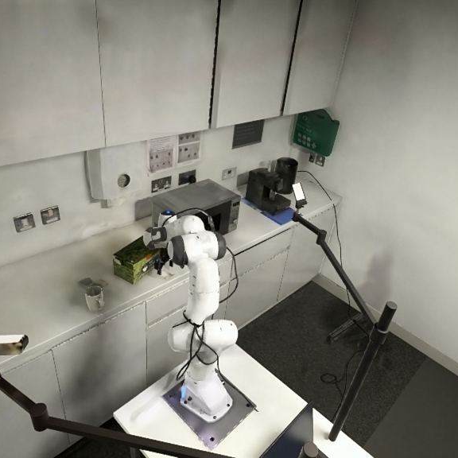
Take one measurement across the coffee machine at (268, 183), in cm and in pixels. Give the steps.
True size ≈ 26.5 cm
Edge pixels: (247, 182), (283, 185)
Size in pixels = sqrt((283 - 247)^2 + (185 - 182)^2) = 36 px
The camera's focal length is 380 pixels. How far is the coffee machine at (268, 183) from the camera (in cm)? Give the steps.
Distance = focal length * true size / size in pixels = 380 * 26.5 / 36 = 279.7 cm
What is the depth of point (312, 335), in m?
2.975
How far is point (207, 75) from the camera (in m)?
1.883
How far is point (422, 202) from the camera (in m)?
2.626
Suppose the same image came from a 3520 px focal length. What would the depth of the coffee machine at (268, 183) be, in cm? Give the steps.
Distance = focal length * true size / size in pixels = 3520 * 26.5 / 36 = 2591.1 cm
